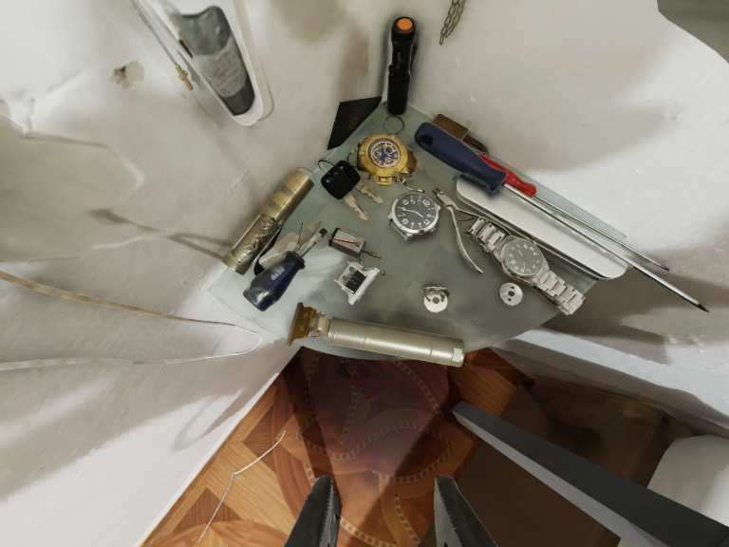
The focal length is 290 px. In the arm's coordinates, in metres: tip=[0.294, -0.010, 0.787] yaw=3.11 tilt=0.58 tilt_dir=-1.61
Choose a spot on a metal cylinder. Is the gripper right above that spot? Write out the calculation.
Metal cylinder: at (340, 336)
Where the gripper would land: (366, 368)
Offset right in the image ≈ -0.025 m
Offset up in the image ≈ 0.054 m
Image right, in the arm's axes = (cos(yaw), sin(yaw)) = (cos(3.11), sin(3.11)) = (-1.000, 0.032)
Image up, in the arm's axes = (-sin(yaw), cos(yaw)) = (-0.032, -1.000)
Move = offset right · image right + offset up · image up = -0.025 · (-1.000, 0.032) + 0.054 · (-0.032, -1.000) = (0.023, -0.055) m
Goal = tip + move = (0.294, -0.010) + (0.023, -0.055) = (0.317, -0.065) m
Distance to move = √(0.023² + (-0.055)²) = 0.060 m
Lined up (within 0.02 m)? 0.060 ≥ 0.02, so no
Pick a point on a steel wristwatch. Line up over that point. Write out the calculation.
Steel wristwatch: at (518, 265)
Where the gripper would land: (366, 368)
Offset right in the image ≈ 0.132 m
Offset up in the image ≈ 0.115 m
Image right, in the arm's axes = (cos(yaw), sin(yaw)) = (cos(3.11), sin(3.11)) = (-1.000, 0.032)
Image up, in the arm's axes = (-sin(yaw), cos(yaw)) = (-0.032, -1.000)
Move = offset right · image right + offset up · image up = 0.132 · (-1.000, 0.032) + 0.115 · (-0.032, -1.000) = (-0.136, -0.111) m
Goal = tip + move = (0.294, -0.010) + (-0.136, -0.111) = (0.158, -0.121) m
Distance to move = √((-0.136)² + (-0.111)²) = 0.176 m
Lined up already (within 0.02 m)? 0.176 ≥ 0.02, so no
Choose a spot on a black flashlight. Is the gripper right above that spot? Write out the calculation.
Black flashlight: at (401, 40)
Where the gripper would land: (366, 368)
Offset right in the image ≈ 0.028 m
Offset up in the image ≈ 0.294 m
Image right, in the arm's axes = (cos(yaw), sin(yaw)) = (cos(3.11), sin(3.11)) = (-1.000, 0.032)
Image up, in the arm's axes = (-sin(yaw), cos(yaw)) = (-0.032, -1.000)
Move = offset right · image right + offset up · image up = 0.028 · (-1.000, 0.032) + 0.294 · (-0.032, -1.000) = (-0.037, -0.293) m
Goal = tip + move = (0.294, -0.010) + (-0.037, -0.293) = (0.257, -0.303) m
Distance to move = √((-0.037)² + (-0.293)²) = 0.295 m
Lined up (within 0.02 m)? 0.295 ≥ 0.02, so no
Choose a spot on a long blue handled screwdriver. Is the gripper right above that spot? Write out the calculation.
Long blue handled screwdriver: at (461, 152)
Where the gripper would land: (366, 368)
Offset right in the image ≈ 0.085 m
Offset up in the image ≈ 0.219 m
Image right, in the arm's axes = (cos(yaw), sin(yaw)) = (cos(3.11), sin(3.11)) = (-1.000, 0.032)
Image up, in the arm's axes = (-sin(yaw), cos(yaw)) = (-0.032, -1.000)
Move = offset right · image right + offset up · image up = 0.085 · (-1.000, 0.032) + 0.219 · (-0.032, -1.000) = (-0.092, -0.216) m
Goal = tip + move = (0.294, -0.010) + (-0.092, -0.216) = (0.202, -0.226) m
Distance to move = √((-0.092)² + (-0.216)²) = 0.235 m
Lined up (within 0.02 m)? 0.235 ≥ 0.02, so no
